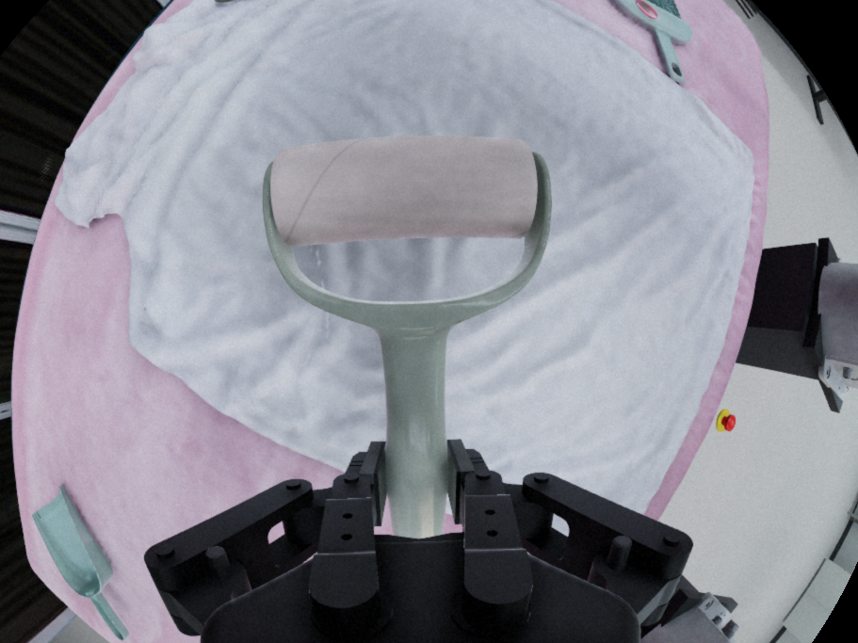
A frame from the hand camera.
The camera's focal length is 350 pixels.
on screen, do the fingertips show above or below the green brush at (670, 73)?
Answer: Below
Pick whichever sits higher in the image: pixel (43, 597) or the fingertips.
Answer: The fingertips
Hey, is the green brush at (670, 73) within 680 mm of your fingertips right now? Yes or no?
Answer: Yes
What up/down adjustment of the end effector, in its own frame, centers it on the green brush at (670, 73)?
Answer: 312 mm up
